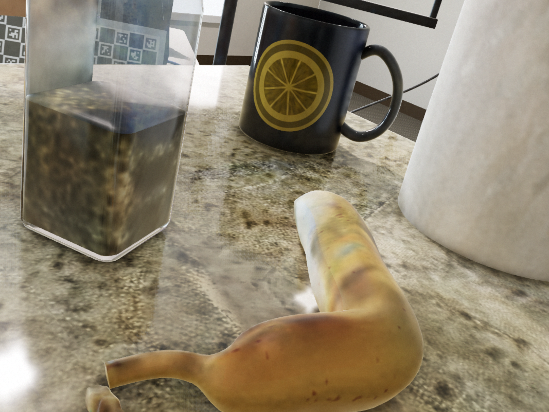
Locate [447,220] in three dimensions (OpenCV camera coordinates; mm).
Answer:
(104, 9, 345)

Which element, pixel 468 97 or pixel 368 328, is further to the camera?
pixel 468 97

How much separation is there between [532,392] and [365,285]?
90mm

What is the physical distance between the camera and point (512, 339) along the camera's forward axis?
0.904 feet

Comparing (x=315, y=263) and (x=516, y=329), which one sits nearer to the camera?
(x=315, y=263)

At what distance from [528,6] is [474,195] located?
103 mm

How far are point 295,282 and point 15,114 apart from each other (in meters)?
0.239

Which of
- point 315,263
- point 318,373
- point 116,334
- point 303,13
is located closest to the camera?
point 318,373

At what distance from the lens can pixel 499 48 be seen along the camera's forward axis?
0.307 metres

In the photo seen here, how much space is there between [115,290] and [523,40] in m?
0.237

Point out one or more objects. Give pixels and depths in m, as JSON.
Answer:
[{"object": "black mug", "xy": [287, 82], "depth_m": 0.418}, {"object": "clear bottle", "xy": [88, 87], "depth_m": 0.223}]

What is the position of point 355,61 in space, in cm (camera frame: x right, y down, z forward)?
(6.0, -10.7, 42.6)

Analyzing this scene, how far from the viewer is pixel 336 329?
19.2 centimetres

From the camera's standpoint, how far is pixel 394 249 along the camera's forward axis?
0.334 metres

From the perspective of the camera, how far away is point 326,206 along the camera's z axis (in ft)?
0.952

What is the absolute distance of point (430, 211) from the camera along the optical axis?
13.96 inches

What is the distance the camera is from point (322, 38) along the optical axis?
0.403 meters

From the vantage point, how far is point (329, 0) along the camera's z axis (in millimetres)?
1164
